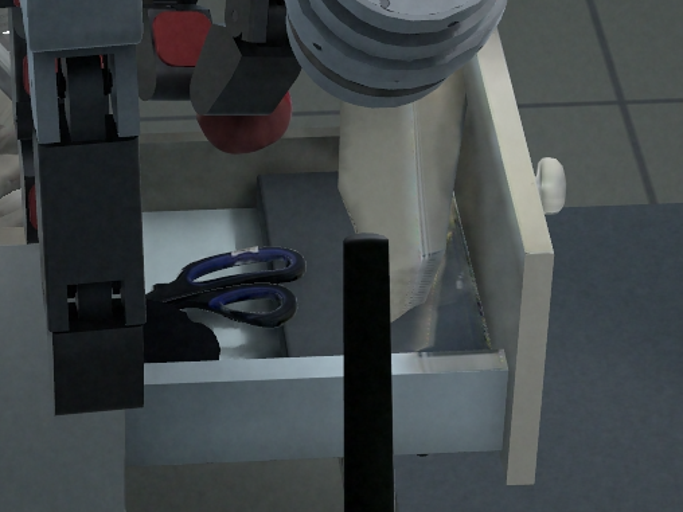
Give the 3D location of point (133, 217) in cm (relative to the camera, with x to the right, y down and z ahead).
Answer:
(-8.4, -1.6, 160.6)

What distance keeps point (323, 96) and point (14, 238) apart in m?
1.55

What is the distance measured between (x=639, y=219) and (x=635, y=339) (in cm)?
13.5

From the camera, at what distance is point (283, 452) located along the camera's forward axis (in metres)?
2.03

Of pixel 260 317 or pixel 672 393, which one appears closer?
pixel 260 317

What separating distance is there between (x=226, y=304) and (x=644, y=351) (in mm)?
396

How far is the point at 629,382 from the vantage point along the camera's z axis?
93.87 inches

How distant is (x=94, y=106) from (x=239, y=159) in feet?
2.04

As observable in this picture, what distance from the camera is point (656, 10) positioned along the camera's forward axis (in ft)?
11.77

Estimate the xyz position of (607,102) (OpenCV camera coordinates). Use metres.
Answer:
(0.232, -0.134, 3.449)

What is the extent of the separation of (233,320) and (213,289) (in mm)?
27

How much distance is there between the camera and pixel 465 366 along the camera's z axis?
6.615 ft

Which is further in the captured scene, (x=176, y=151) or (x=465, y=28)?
(x=176, y=151)

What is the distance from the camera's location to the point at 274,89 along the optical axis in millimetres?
1987

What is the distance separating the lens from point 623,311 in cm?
244.7

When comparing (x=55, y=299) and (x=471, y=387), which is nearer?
(x=55, y=299)

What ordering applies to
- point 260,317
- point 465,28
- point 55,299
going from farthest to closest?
point 260,317, point 55,299, point 465,28

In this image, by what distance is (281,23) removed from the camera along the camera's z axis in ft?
6.43

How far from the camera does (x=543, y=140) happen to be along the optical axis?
3.40m

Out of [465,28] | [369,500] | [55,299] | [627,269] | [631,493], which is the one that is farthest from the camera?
[627,269]

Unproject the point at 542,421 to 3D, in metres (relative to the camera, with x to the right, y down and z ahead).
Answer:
(0.119, 0.098, 2.349)

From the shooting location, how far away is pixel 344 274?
1868 millimetres
